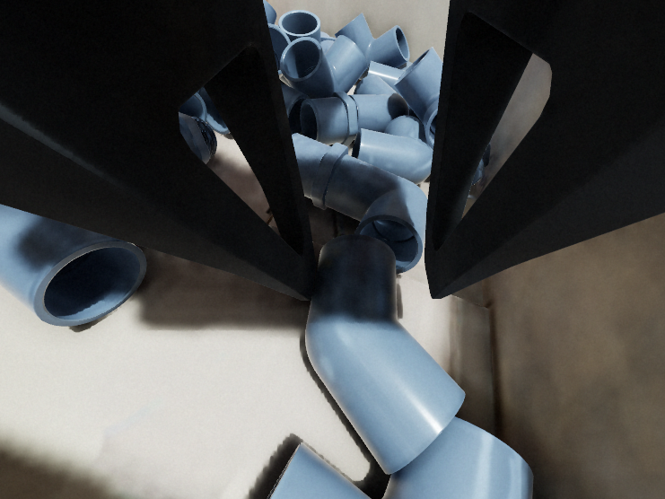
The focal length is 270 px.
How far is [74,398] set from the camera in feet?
0.226

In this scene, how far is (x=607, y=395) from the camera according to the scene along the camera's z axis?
0.171 ft

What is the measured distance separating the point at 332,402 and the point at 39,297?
0.247ft

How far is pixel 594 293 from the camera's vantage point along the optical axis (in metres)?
0.063

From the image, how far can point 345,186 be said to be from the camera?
116 mm

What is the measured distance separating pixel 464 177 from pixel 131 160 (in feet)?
0.206

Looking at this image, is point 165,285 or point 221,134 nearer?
point 165,285

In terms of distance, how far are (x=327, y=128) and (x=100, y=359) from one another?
0.456ft

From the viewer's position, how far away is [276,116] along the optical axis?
6.3cm

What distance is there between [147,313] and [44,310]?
0.023 metres

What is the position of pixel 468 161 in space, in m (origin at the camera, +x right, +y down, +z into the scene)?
(0.031, -0.020, 0.061)

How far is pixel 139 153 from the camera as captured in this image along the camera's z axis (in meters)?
0.027

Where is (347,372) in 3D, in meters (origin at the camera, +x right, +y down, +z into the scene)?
(0.004, 0.028, 0.062)

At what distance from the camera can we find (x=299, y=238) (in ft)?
0.249

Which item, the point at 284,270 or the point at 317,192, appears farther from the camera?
the point at 317,192

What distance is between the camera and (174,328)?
0.083 metres

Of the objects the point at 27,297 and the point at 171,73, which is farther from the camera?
the point at 27,297
